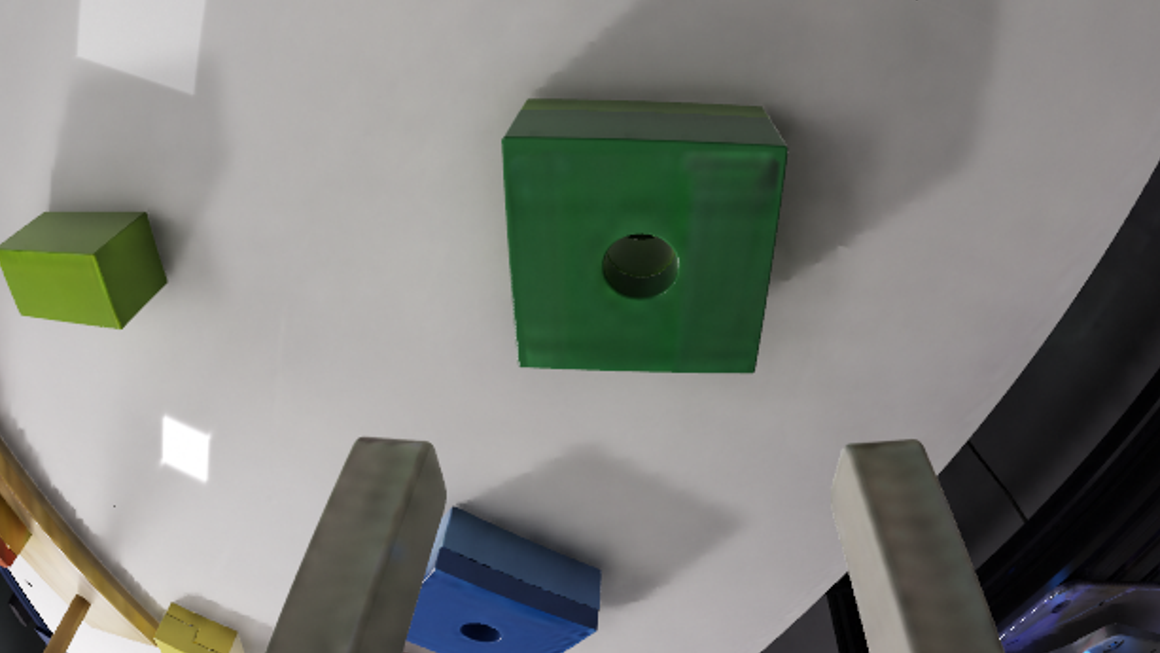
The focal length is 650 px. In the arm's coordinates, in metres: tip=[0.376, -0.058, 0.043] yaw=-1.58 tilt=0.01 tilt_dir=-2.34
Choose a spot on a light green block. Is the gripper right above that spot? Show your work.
Light green block: pixel (108, 250)
Where the gripper would land: (638, 350)
Offset right in the picture ~ -0.160 m
Offset up in the picture ~ 0.025 m
Picture right, in the arm's axes = (cos(yaw), sin(yaw)) = (cos(-1.58), sin(-1.58)) = (-0.009, -1.000)
Picture up, in the arm's axes = (-sin(yaw), cos(yaw)) = (1.000, -0.009)
Move = offset right * picture right + offset up * picture up = -0.160 * (-0.009, -1.000) + 0.025 * (1.000, -0.009) = (0.026, 0.160) m
Target = tip + move = (0.376, -0.058) + (0.026, 0.160) = (0.402, 0.102) m
Length of the move = sqrt(0.026**2 + 0.160**2) = 0.162 m
Lined up (within 0.02 m)? 0.162 >= 0.02, so no
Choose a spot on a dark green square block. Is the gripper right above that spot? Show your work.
Dark green square block: pixel (574, 216)
Where the gripper would land: (638, 350)
Offset right in the picture ~ -0.013 m
Offset up in the picture ~ 0.036 m
Picture right, in the arm's axes = (cos(yaw), sin(yaw)) = (cos(-1.58), sin(-1.58)) = (-0.009, -1.000)
Picture up, in the arm's axes = (-sin(yaw), cos(yaw)) = (1.000, -0.009)
Move = offset right * picture right + offset up * picture up = -0.013 * (-0.009, -1.000) + 0.036 * (1.000, -0.009) = (0.036, 0.013) m
Target = tip + move = (0.376, -0.058) + (0.036, 0.013) = (0.412, -0.045) m
Length of the move = sqrt(0.036**2 + 0.013**2) = 0.038 m
Lined up (within 0.02 m)? 0.038 >= 0.02, so no
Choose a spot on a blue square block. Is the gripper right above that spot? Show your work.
Blue square block: pixel (528, 625)
Where the gripper would land: (638, 350)
Offset right in the picture ~ -0.045 m
Offset up in the picture ~ -0.137 m
Picture right, in the arm's axes = (cos(yaw), sin(yaw)) = (cos(-1.58), sin(-1.58)) = (-0.009, -1.000)
Picture up, in the arm's axes = (-sin(yaw), cos(yaw)) = (1.000, -0.009)
Move = offset right * picture right + offset up * picture up = -0.045 * (-0.009, -1.000) + (-0.137) * (1.000, -0.009) = (-0.137, 0.046) m
Target = tip + move = (0.376, -0.058) + (-0.137, 0.046) = (0.239, -0.012) m
Length of the move = sqrt((-0.137)**2 + 0.046**2) = 0.145 m
Lined up (within 0.02 m)? 0.145 >= 0.02, so no
